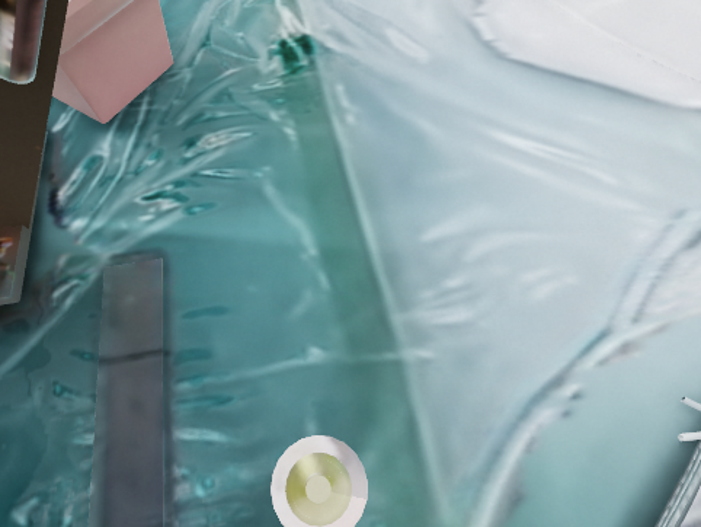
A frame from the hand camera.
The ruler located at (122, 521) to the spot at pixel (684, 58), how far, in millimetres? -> roughly 522 millimetres
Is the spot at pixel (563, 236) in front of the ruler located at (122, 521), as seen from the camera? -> nope
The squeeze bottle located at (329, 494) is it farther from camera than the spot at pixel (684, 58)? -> nope
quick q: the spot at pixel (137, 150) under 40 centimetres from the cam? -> yep
